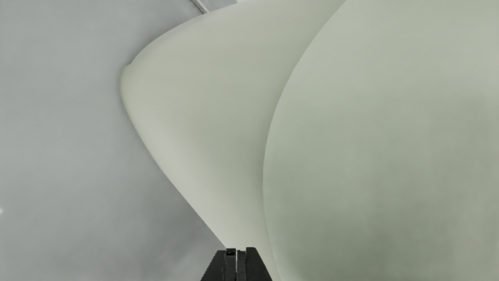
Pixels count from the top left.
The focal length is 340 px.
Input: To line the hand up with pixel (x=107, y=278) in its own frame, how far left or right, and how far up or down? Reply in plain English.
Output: To line the gripper up with pixel (x=107, y=278) in its own frame, it should move 7.0 in left and 11.3 in down.
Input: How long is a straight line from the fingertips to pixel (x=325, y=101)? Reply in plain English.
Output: The gap is 2.0 in.
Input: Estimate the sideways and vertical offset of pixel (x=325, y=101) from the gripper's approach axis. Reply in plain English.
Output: It's 0.9 in right and 1.8 in up in the gripper's frame.
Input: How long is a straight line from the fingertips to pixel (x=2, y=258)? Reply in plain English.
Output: The gap is 15.9 in.
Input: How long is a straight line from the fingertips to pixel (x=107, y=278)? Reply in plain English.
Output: The gap is 16.7 in.
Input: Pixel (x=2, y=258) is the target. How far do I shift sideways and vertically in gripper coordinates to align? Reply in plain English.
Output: The alignment correction needed for pixel (x=2, y=258) in the tool frame is 10.5 in left and 8.3 in down.
